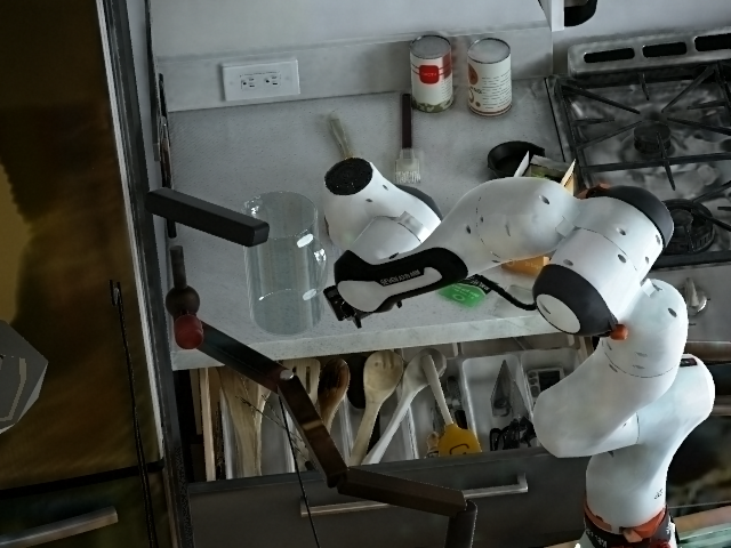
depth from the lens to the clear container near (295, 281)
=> 14.7 ft
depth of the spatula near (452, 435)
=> 14.8 ft
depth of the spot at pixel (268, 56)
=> 16.3 ft
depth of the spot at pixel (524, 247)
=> 12.5 ft
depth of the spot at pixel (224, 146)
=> 16.2 ft
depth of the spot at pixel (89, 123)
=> 13.1 ft
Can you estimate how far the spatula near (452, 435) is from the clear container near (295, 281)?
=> 1.1 ft
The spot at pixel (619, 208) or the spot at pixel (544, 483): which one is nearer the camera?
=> the spot at pixel (619, 208)
